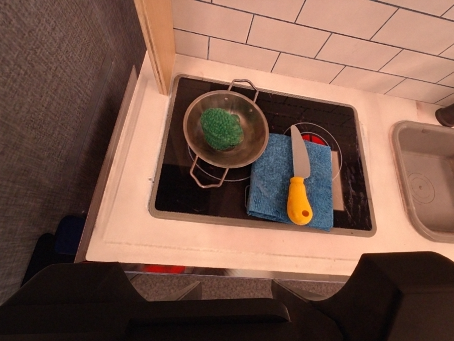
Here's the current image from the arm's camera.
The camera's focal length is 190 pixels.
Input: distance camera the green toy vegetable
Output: Roughly 19.3 centimetres.
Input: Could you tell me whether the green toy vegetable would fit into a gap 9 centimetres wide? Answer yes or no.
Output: Yes.
